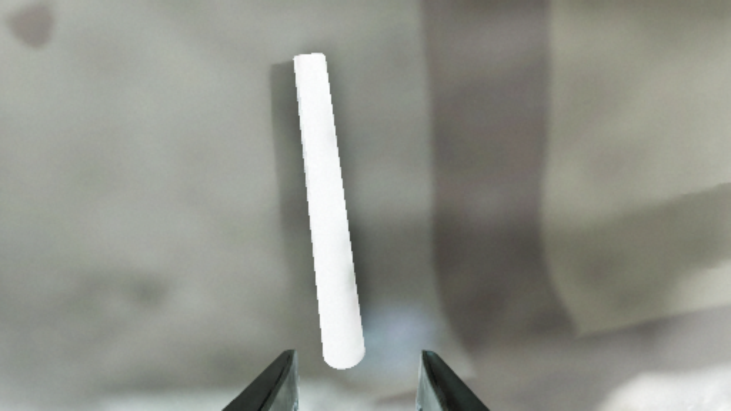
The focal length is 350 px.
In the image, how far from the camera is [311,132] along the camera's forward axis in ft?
0.491

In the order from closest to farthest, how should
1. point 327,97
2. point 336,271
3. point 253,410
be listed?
point 253,410 < point 327,97 < point 336,271

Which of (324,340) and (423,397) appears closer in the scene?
(423,397)

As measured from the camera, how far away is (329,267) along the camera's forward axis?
0.169 metres

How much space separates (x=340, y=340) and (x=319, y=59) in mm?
137

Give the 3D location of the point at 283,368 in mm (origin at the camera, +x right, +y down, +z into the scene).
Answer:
(-19, 38, 81)

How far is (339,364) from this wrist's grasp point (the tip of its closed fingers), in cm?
10.3

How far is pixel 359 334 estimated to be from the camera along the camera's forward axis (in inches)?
7.38

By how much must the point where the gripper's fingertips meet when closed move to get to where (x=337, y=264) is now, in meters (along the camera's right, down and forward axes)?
(-0.011, -0.016, 0.076)

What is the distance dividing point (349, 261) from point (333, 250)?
0.039 feet

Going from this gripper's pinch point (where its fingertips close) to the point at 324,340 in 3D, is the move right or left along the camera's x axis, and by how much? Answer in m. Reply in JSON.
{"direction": "left", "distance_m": 0.020}

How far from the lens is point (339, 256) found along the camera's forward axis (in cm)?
16.8

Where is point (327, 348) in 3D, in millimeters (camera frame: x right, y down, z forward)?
(-20, 78, 187)

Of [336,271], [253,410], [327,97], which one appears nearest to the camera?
[253,410]

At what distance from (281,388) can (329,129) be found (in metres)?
0.107

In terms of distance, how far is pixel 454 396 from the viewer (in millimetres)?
69

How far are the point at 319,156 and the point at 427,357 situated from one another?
3.77 inches

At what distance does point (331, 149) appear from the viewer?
15.4cm

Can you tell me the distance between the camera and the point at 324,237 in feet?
0.540

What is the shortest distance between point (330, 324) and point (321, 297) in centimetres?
1.6

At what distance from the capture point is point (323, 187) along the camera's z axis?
0.157 meters

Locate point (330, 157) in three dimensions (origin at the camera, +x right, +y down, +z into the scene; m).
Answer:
(-0.016, -0.021, 0.155)

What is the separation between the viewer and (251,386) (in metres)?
0.072

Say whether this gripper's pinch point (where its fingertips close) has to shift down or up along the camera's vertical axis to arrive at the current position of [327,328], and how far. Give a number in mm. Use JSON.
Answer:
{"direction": "down", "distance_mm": 20}

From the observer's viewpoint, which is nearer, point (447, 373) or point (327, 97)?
point (447, 373)

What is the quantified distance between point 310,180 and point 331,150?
17 millimetres

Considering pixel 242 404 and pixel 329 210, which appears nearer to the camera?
pixel 242 404
